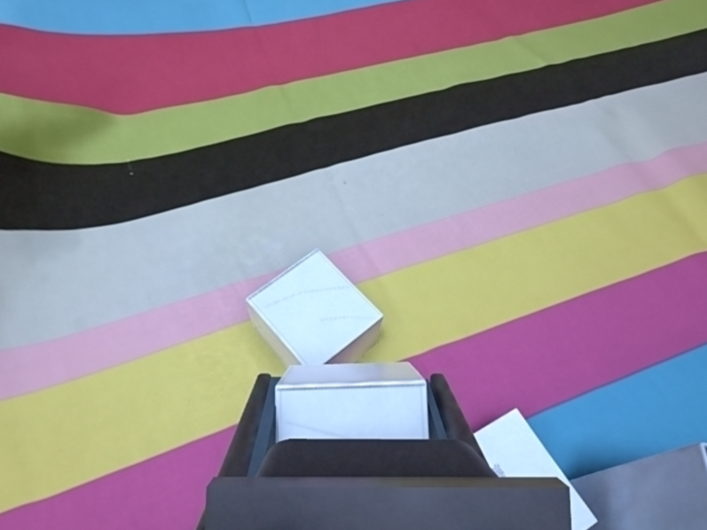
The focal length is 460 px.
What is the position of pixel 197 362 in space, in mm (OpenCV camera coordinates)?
(-72, 45, 209)

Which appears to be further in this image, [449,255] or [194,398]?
[449,255]

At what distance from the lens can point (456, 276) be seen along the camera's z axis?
0.793ft

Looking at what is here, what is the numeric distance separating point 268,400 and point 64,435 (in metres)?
0.126

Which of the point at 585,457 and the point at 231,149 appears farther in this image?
the point at 231,149

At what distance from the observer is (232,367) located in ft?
0.686

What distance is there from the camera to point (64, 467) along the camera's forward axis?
18.4cm

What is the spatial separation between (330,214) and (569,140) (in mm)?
167

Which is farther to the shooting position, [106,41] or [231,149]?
[106,41]

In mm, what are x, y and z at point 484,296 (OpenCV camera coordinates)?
(67, 16, 236)

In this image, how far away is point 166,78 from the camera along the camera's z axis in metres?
0.311

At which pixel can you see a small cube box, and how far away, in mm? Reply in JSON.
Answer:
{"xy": [331, 308], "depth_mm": 191}

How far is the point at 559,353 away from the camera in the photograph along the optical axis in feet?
0.731

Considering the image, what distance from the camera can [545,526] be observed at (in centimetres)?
3.5

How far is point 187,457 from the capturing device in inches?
7.41

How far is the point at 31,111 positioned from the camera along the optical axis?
25.0cm

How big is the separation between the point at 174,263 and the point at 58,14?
0.682 ft

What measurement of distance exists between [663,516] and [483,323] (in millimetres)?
107
